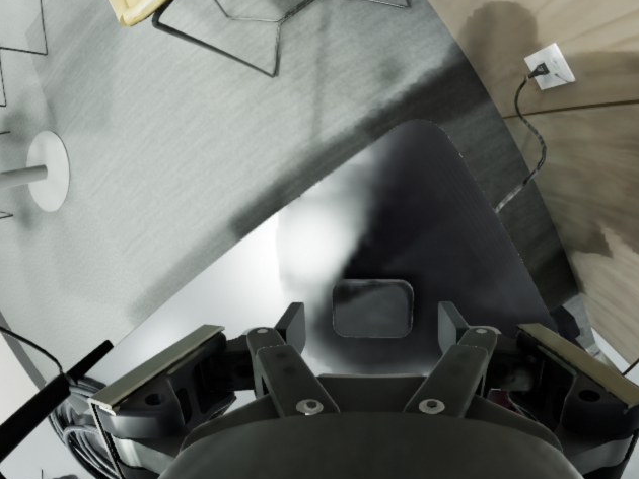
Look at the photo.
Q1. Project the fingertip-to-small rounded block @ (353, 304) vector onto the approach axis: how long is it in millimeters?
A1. 8 millimeters

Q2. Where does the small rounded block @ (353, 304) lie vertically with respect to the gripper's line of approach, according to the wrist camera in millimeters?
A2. up: 7 millimeters

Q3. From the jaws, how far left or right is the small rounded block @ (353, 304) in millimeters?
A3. left: 10 millimeters

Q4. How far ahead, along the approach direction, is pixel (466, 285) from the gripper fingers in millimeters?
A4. 14 millimeters

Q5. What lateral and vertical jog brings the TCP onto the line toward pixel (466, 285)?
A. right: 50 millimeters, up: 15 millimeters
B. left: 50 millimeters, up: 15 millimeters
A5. A.

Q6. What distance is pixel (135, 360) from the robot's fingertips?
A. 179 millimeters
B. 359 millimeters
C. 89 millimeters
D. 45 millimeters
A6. A.

